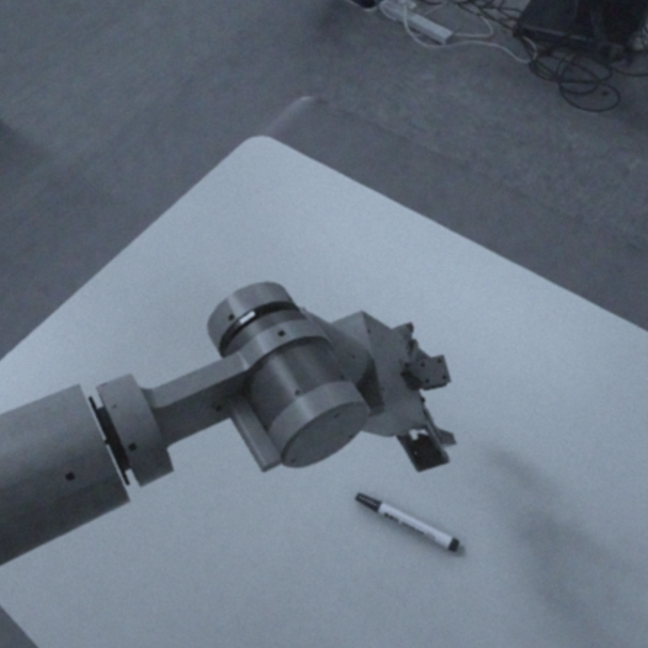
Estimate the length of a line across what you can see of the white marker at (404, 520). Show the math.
Real span: about 12.0 cm
Endpoints: (365, 501), (457, 546)
Apparent span = sqrt((457 - 365)^2 + (546 - 501)^2) = 102 px
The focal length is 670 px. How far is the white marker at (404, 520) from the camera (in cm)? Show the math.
Depth = focal length * real span / apparent span = 670 * 12.0 / 102 = 78.8 cm
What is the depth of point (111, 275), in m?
1.039
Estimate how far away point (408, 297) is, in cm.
96.8
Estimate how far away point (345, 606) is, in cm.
75.8
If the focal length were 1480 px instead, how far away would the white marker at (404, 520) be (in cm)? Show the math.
Depth = focal length * real span / apparent span = 1480 * 12.0 / 102 = 174.1 cm
